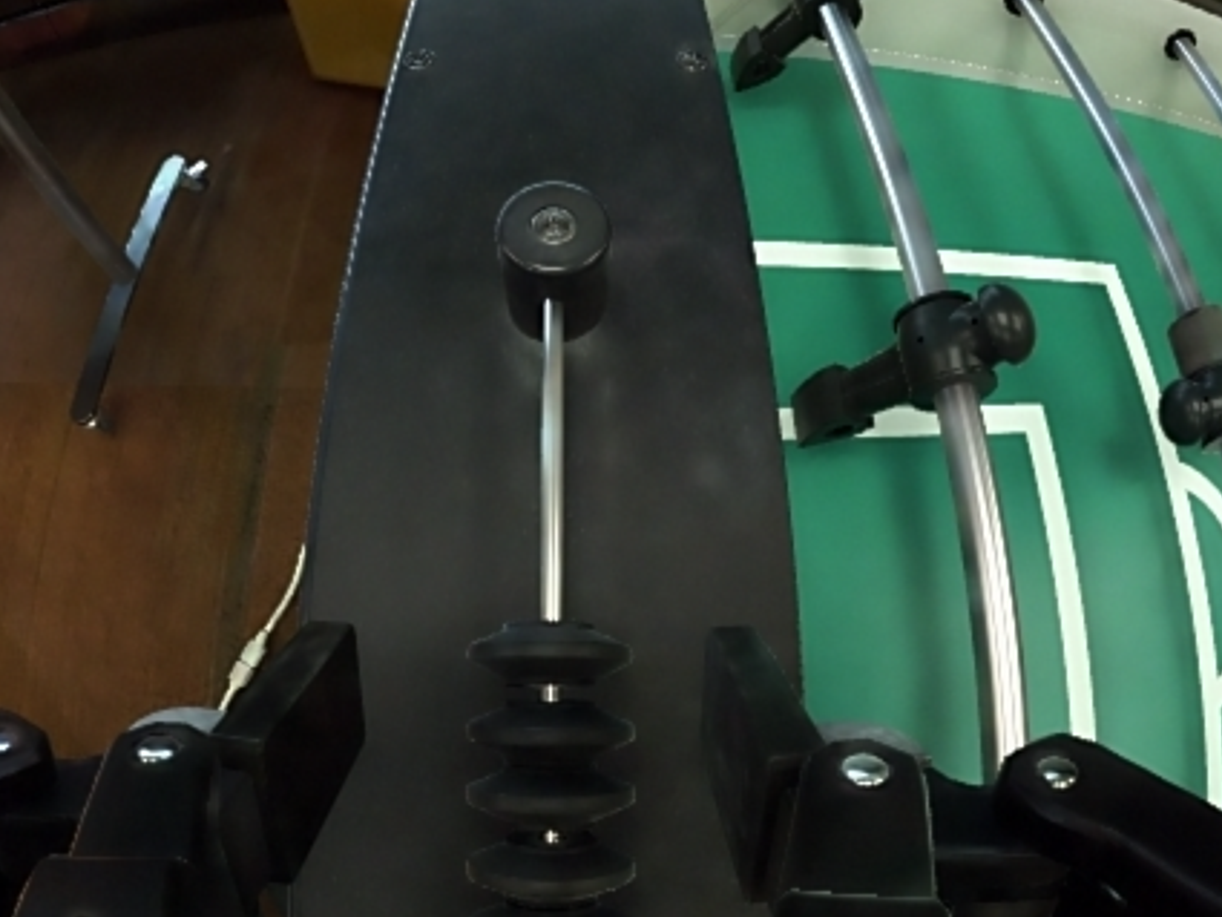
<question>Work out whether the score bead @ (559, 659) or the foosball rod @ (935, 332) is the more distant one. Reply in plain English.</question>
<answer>It would be the foosball rod.</answer>
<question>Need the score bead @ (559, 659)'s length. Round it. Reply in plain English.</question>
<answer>I'd say 3 centimetres.</answer>
